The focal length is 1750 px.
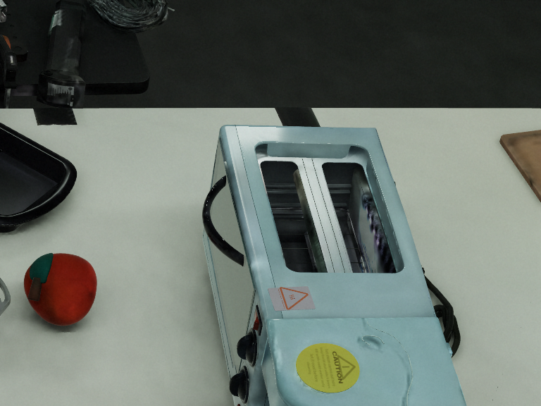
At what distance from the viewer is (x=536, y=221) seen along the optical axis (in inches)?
88.36

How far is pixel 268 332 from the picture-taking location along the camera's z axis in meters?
1.705

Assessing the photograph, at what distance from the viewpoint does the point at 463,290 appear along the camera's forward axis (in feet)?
6.948

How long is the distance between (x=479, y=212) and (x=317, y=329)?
0.581 metres

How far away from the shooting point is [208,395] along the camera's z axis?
1909 millimetres

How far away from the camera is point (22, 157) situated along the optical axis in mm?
2144

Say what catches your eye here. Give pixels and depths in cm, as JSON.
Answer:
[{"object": "toaster oven power cord", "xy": [450, 310], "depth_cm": 205.0}, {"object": "red plush toy", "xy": [69, 298], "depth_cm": 190.2}]

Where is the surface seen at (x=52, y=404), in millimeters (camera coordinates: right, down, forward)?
(-232, 214, 1859)

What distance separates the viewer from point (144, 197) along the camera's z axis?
2.142 metres

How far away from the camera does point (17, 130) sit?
2.195 meters

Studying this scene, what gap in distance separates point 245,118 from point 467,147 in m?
0.301

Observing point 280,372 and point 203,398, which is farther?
point 203,398

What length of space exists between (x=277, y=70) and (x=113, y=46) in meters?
1.381

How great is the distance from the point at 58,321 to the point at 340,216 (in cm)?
35.7

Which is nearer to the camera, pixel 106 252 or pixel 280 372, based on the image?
pixel 280 372

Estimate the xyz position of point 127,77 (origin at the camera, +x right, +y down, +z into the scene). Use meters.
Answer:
(-0.188, -0.165, 2.312)

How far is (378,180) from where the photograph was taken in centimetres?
191.3
